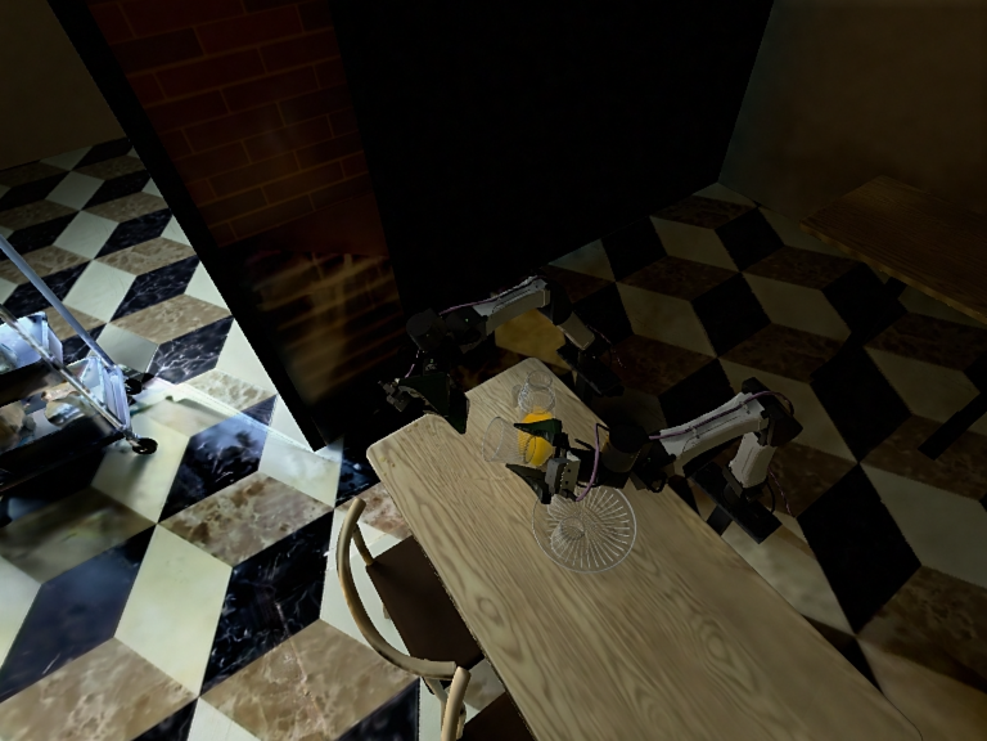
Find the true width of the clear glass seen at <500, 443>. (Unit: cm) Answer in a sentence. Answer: I'd say 10.0 centimeters.
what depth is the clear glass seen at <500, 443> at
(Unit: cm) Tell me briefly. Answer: Approximately 91.7 centimeters.
